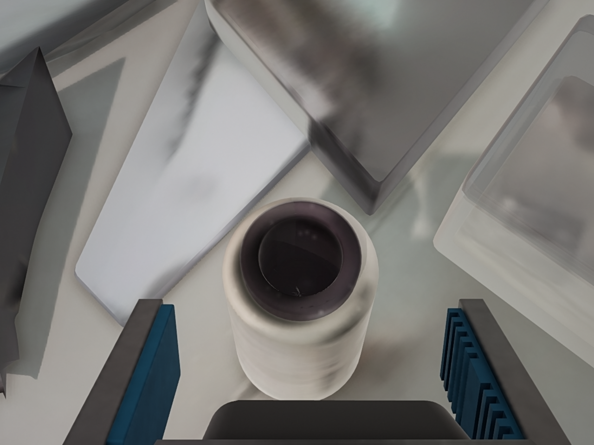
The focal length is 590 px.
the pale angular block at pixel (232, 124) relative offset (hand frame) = Left 36 millimetres, up 13 millimetres and forward 166 millimetres.
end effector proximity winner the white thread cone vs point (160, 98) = The white thread cone.
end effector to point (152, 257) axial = 115 millimetres.
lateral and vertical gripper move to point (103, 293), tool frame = Left 89 millimetres and down 47 millimetres.
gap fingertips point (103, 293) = 144 millimetres.
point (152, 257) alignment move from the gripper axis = Left 69 millimetres and down 36 millimetres.
